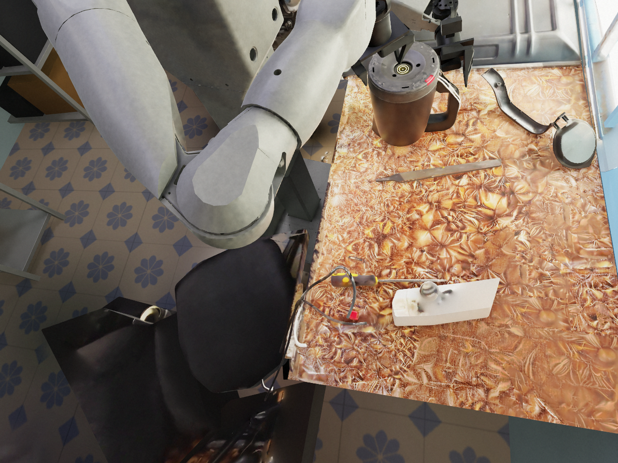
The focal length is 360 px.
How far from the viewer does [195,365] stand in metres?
1.192

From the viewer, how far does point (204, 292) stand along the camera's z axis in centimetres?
124.8

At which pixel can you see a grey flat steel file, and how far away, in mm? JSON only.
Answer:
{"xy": [467, 169], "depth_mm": 866}

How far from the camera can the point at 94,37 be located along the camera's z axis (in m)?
0.436

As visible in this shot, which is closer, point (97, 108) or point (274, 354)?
point (97, 108)

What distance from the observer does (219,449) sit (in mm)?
1283

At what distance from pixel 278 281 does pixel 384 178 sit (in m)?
0.528

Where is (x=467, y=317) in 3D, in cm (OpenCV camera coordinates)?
(32.5, 17.6, 73.6)

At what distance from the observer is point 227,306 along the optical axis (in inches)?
48.33

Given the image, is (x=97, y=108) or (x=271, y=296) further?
(x=271, y=296)

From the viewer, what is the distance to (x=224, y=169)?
0.403 m

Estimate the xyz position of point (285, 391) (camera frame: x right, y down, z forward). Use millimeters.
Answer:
(-80, 550, 1226)

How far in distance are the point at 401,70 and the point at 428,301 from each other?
50.7cm

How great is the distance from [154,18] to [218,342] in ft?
3.072

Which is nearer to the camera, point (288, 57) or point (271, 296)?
point (288, 57)

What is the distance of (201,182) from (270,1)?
1.891 ft

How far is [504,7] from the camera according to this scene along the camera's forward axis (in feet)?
3.187

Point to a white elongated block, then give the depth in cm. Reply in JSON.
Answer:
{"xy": [430, 309], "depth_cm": 73.8}

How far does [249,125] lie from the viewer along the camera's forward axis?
42.0 cm

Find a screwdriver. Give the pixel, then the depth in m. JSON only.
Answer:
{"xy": [363, 279], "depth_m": 0.797}
